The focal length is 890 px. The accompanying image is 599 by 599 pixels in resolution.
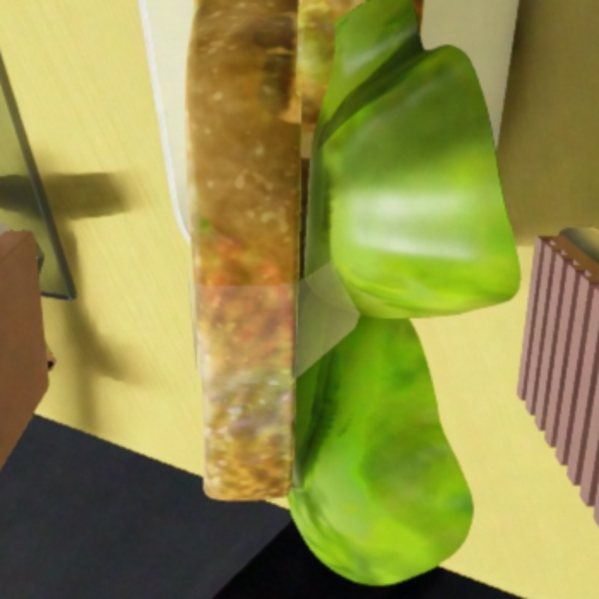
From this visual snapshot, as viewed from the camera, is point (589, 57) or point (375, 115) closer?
point (375, 115)

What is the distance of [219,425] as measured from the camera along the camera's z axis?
5.40 inches

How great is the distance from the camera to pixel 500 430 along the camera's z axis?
0.29 m

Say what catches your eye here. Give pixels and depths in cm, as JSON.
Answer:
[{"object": "sandwich", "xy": [367, 187], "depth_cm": 11.3}]

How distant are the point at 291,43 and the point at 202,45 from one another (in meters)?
0.01

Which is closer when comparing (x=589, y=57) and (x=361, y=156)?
(x=361, y=156)

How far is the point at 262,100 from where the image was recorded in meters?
0.12

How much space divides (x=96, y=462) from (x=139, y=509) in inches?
5.14

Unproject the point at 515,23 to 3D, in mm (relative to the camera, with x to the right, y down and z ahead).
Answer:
(48, -61, 208)

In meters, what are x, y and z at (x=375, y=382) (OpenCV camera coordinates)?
(0.012, 0.014, 0.143)

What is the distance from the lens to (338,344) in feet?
0.46

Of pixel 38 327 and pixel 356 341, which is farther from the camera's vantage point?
pixel 356 341

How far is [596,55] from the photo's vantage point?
19.9 centimetres

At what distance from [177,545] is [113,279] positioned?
4.403ft

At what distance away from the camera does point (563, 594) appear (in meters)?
0.31

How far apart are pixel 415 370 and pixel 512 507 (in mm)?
184

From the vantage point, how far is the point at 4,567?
1413mm

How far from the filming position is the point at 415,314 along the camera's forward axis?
0.13 meters
